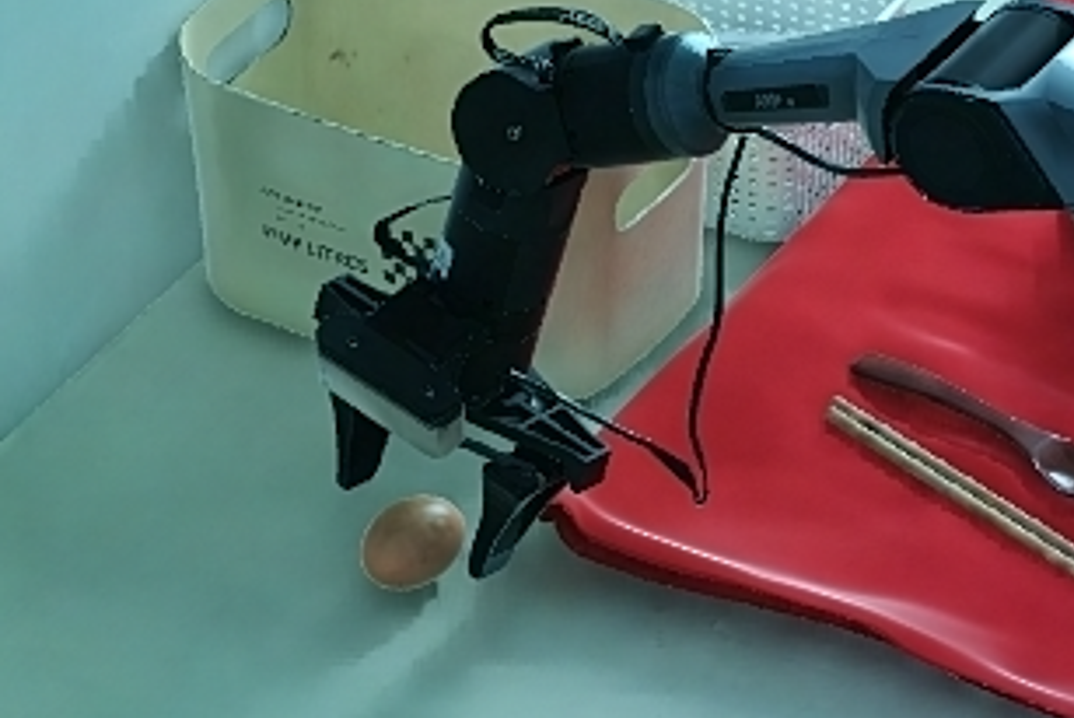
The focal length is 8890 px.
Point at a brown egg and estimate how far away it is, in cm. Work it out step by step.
Pixel: (404, 562)
Opposite edges: (372, 581), (450, 503)
Span in pixels = √((450 - 372)² + (581 - 503)²) = 110 px
Physical span ≈ 5.3 cm
Depth = focal length · physical span / span in pixels = 8890 · 5.3 / 110 = 428.3 cm
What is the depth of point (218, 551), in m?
4.206
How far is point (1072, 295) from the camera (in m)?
4.387
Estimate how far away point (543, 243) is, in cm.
406.8
